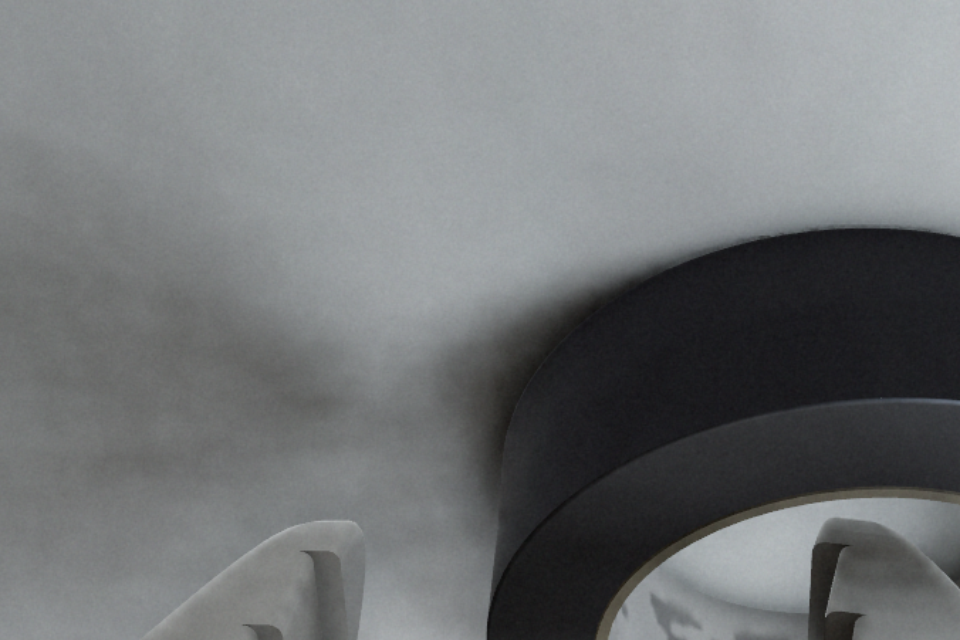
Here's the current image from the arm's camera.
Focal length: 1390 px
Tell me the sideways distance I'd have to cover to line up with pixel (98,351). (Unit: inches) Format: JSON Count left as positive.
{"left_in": 1.5}
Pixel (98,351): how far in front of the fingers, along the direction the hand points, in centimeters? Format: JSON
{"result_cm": 1.0}
